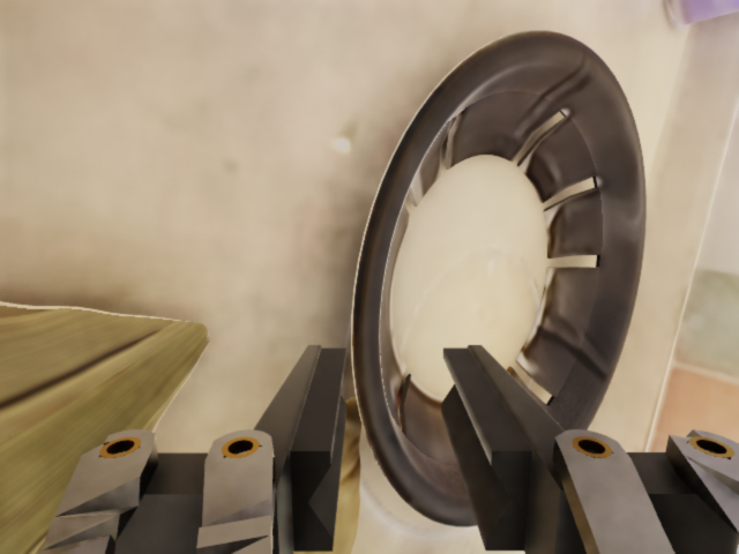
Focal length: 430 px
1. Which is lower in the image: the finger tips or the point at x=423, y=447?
The point at x=423, y=447
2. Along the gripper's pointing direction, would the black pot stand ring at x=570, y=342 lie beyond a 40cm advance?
No
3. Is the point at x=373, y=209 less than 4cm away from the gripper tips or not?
No
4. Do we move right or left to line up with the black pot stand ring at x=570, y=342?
Right
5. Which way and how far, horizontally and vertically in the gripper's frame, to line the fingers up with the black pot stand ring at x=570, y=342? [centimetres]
Right by 14.0cm / down by 5.1cm
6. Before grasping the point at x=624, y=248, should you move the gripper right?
Yes
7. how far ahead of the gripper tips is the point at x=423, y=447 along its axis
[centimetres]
7.8cm
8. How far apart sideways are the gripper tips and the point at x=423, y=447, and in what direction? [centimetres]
Right by 2.0cm
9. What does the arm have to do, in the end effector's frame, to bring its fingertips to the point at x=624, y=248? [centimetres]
Right by 17.3cm / up by 1.8cm / forward by 17.9cm
